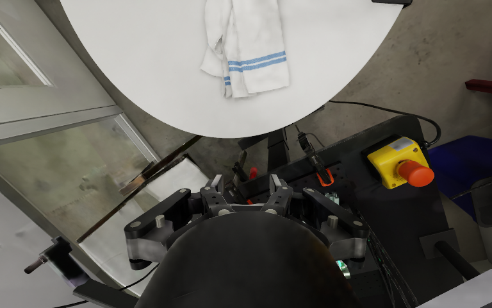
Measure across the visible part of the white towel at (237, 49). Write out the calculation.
Real size ≈ 20.7 cm
Opposite edges: (207, 49), (285, 49)
Apparent size = 285 - 207 = 78 px
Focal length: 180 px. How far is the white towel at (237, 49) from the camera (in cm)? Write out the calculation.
Distance from the camera = focal length * real size / apparent size = 180 * 20.7 / 78 = 47.8 cm
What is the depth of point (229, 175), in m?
1.46
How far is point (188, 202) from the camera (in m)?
0.14
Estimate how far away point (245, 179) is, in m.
0.53
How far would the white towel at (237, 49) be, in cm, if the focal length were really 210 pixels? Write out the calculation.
Distance from the camera = focal length * real size / apparent size = 210 * 20.7 / 78 = 55.7 cm
